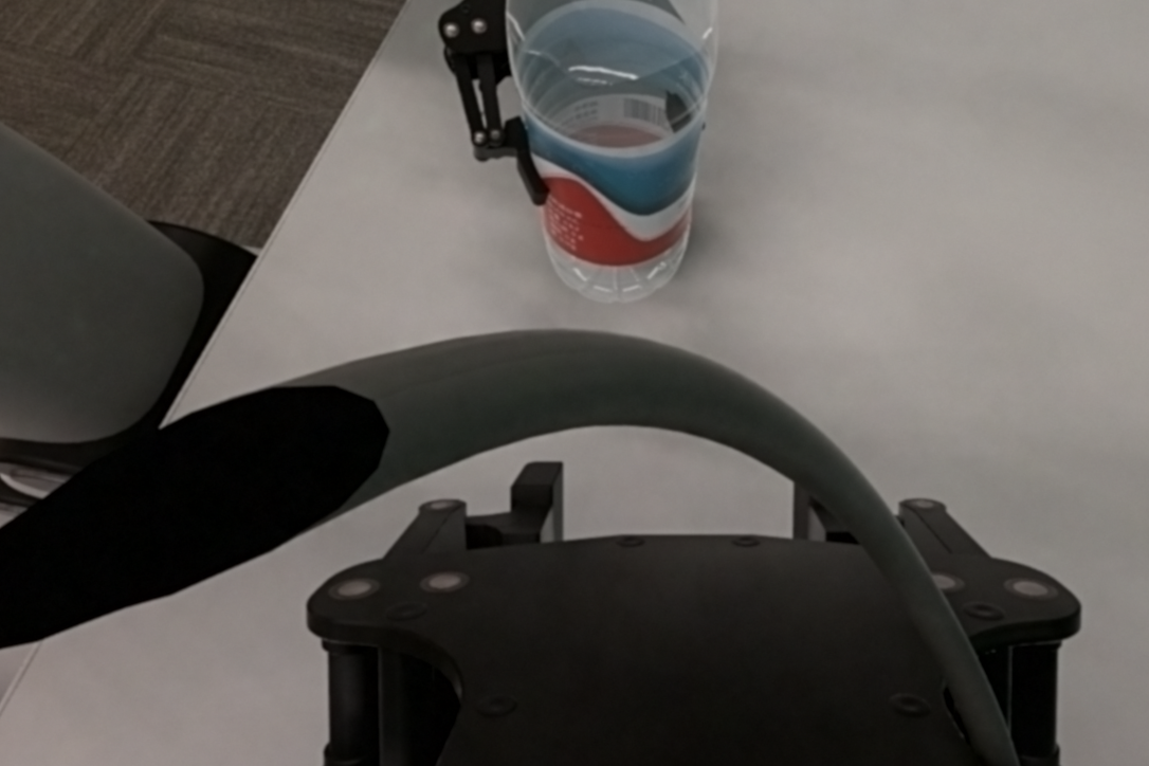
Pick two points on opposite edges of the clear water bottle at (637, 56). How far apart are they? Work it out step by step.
Physical size: about 6.4 cm
Edges: (510, 56), (716, 56)
Size in pixels = 716 - 510 = 206 px
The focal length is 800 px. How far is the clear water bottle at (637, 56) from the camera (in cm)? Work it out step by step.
Distance = focal length * physical size / size in pixels = 800 * 6.4 / 206 = 24.9 cm
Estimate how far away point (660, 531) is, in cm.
32.3
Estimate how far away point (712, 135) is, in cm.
41.6
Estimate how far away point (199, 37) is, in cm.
142.7
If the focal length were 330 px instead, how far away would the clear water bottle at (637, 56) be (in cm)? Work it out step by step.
Distance = focal length * physical size / size in pixels = 330 * 6.4 / 206 = 10.3 cm
